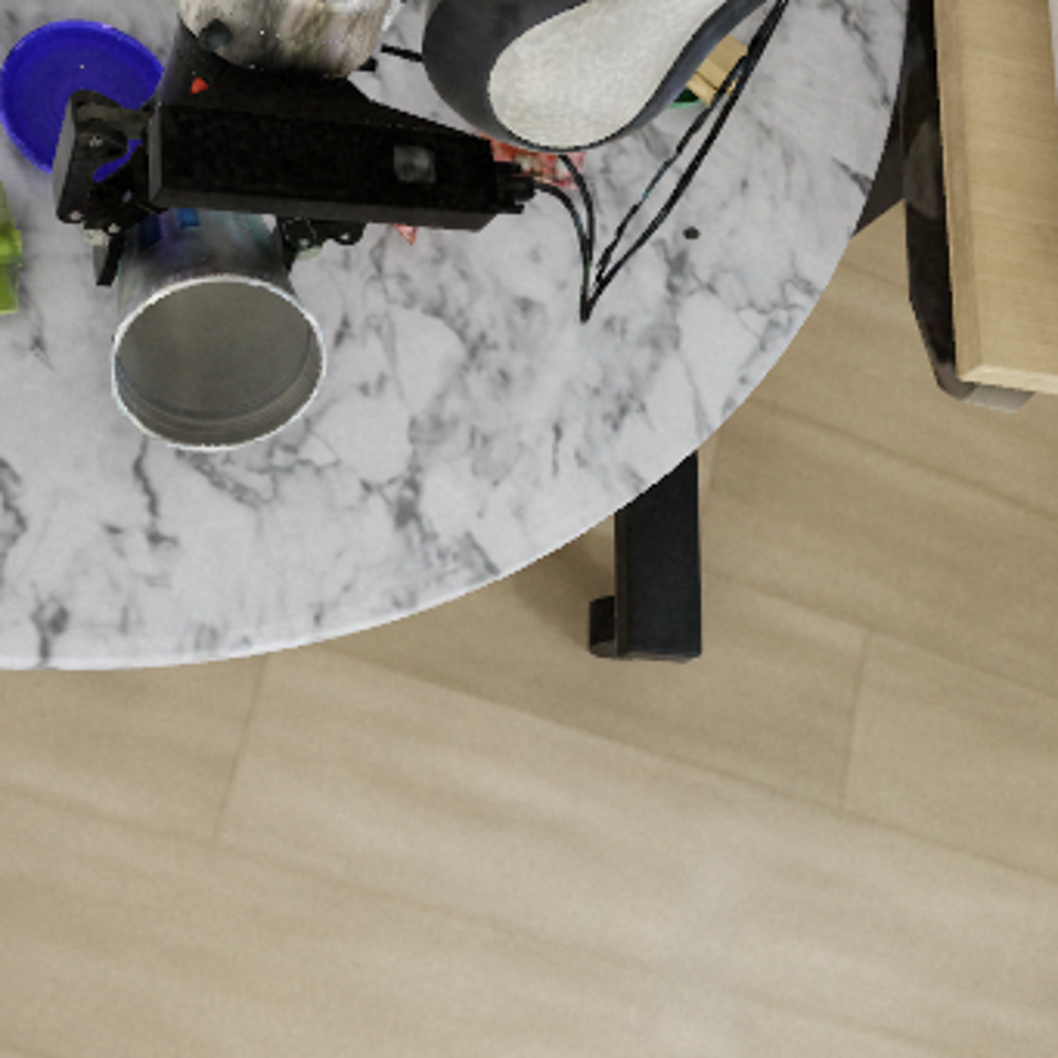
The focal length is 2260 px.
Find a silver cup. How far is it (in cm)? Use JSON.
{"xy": [172, 361], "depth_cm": 106.9}
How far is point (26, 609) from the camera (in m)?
1.033
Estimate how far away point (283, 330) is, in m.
1.071
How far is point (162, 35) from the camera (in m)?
1.159
